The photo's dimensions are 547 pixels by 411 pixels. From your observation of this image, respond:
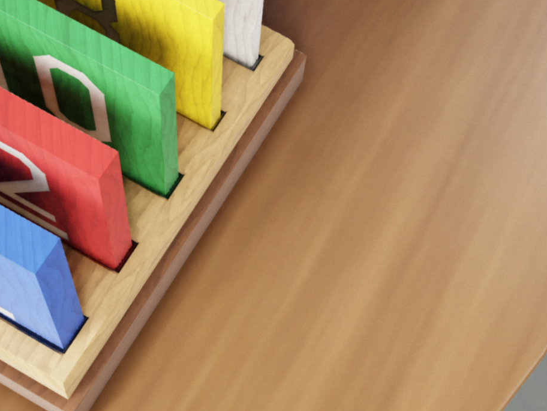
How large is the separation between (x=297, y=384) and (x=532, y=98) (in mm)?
174

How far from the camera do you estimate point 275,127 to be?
510mm

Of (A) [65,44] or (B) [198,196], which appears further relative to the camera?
(B) [198,196]

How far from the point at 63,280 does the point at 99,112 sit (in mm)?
69

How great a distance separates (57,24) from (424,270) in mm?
192

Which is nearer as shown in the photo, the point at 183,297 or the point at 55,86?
the point at 55,86

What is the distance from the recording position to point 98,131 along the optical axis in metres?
0.434

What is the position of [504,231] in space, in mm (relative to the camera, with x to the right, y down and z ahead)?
(101, 11, 497)

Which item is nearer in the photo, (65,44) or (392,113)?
(65,44)

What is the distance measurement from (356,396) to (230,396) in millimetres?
51

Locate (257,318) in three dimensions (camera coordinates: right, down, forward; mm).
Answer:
(-7, 47, 475)

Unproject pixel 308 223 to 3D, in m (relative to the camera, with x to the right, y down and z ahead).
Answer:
(0.015, 0.008, 0.493)

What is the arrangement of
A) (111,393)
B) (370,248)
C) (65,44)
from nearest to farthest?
(65,44)
(111,393)
(370,248)

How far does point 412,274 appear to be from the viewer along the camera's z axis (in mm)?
486

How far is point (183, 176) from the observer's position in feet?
1.495

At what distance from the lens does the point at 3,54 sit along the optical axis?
419 mm

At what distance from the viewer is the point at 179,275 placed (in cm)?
48.0

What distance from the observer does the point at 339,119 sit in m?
0.514

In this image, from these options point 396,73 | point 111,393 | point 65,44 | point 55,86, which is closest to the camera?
point 65,44

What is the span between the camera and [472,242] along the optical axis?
494 millimetres

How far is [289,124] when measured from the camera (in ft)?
1.677

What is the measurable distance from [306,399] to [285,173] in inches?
3.97

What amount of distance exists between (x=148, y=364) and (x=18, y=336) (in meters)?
0.060
